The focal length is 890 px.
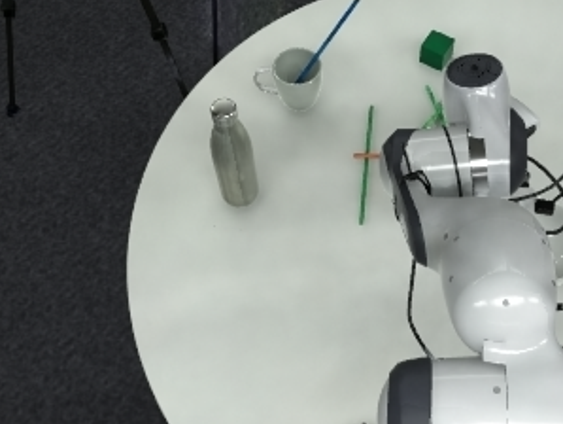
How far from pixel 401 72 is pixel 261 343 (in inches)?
23.64

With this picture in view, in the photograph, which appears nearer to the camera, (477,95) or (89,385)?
(477,95)

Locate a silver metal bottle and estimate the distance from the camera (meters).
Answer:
(237, 158), 1.434 meters

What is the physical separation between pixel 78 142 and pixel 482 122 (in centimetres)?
172.5

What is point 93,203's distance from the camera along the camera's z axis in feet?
8.095

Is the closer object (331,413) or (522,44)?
(331,413)

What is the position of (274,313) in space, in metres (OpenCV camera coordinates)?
(-0.010, 0.163, 1.468)

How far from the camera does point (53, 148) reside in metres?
2.569

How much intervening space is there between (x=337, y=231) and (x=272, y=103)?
0.995 ft

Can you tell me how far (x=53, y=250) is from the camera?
94.57 inches

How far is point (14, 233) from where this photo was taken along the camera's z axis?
243.7cm

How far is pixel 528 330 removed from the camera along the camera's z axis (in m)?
0.774

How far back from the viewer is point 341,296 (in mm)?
1474

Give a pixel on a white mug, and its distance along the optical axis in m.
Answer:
(305,89), 1.590 m

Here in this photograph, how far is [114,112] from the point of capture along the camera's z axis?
2.619 m

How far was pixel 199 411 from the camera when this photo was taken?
139.6cm

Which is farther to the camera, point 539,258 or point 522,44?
point 522,44

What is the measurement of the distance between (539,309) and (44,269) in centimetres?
181.2

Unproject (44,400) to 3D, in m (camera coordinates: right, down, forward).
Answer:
(-0.562, 0.444, 2.200)
